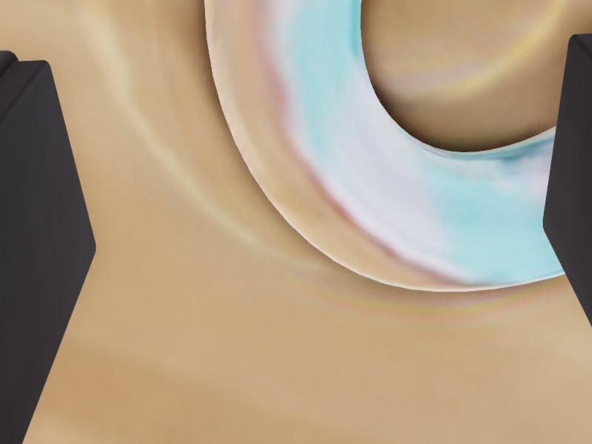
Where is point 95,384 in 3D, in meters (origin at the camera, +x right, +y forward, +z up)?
(-0.038, 0.145, -0.031)

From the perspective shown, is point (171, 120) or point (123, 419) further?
point (123, 419)

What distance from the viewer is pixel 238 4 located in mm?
104

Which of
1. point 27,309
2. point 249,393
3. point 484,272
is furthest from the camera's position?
point 249,393

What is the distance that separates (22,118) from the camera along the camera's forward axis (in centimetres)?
6.4

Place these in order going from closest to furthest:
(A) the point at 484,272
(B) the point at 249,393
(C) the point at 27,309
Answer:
(C) the point at 27,309 → (A) the point at 484,272 → (B) the point at 249,393

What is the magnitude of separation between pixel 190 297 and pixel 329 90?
0.165 ft

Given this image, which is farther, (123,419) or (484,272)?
(123,419)

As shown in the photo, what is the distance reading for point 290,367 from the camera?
143mm

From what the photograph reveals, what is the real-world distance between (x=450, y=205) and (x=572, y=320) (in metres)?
0.041

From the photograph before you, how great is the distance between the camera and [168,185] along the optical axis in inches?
5.14

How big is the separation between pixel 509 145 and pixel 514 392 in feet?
0.164

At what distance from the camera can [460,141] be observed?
0.416 feet

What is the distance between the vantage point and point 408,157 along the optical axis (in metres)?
0.115

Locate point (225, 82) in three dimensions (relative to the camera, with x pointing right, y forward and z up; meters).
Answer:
(-0.010, 0.110, 0.020)

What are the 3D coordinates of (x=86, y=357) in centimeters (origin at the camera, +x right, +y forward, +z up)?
(-4.0, 14.3, -2.6)

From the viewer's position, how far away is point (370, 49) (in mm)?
122

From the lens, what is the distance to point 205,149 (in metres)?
0.128

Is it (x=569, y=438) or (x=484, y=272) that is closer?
(x=484, y=272)

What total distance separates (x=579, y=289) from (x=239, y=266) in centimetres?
7.5

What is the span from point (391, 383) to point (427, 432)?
0.014 m

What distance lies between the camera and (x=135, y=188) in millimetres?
131

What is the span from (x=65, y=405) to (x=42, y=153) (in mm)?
91
